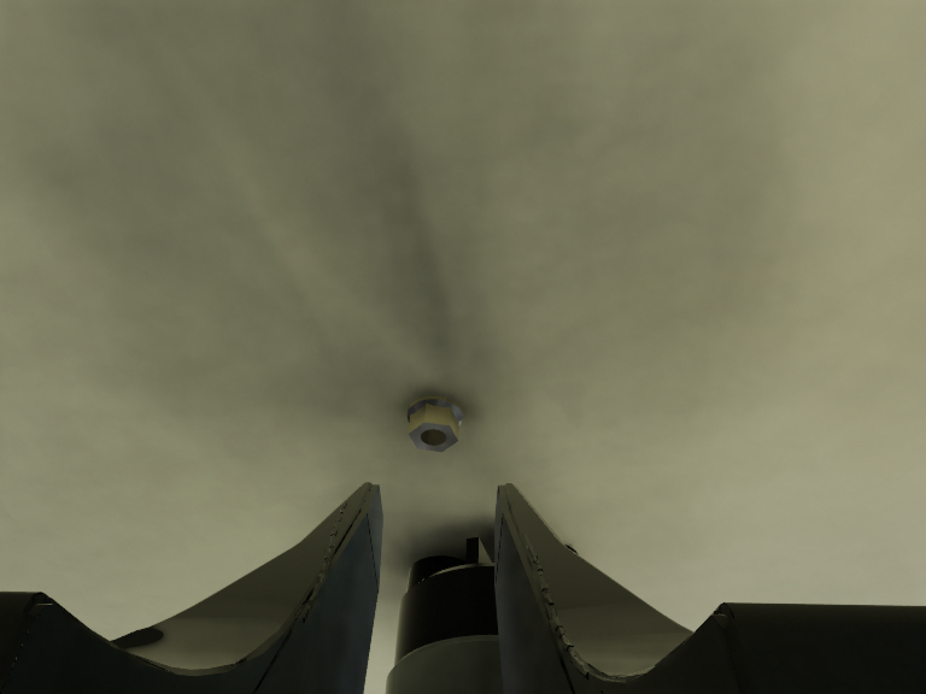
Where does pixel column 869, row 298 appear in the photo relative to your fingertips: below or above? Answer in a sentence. In the photo, pixel column 869, row 298 is above the fingertips.
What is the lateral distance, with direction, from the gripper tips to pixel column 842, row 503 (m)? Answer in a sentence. The lateral shift required before the jaws line up with pixel column 842, row 503 is 0.090 m to the right.
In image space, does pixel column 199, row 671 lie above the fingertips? No.
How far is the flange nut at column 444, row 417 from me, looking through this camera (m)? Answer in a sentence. The camera is separated from the flange nut at column 444, row 417 by 0.161 m.
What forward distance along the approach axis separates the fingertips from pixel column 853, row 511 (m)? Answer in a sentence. The gripper's remaining advance to be level with pixel column 853, row 511 is 0.023 m.
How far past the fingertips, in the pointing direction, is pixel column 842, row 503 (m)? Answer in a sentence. Along the gripper's pointing direction, pixel column 842, row 503 lies ahead of the fingertips by 0.023 m.
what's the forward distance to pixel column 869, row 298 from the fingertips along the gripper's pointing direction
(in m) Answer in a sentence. Projected onto the approach axis, the distance from the fingertips to pixel column 869, row 298 comes to 0.022 m.
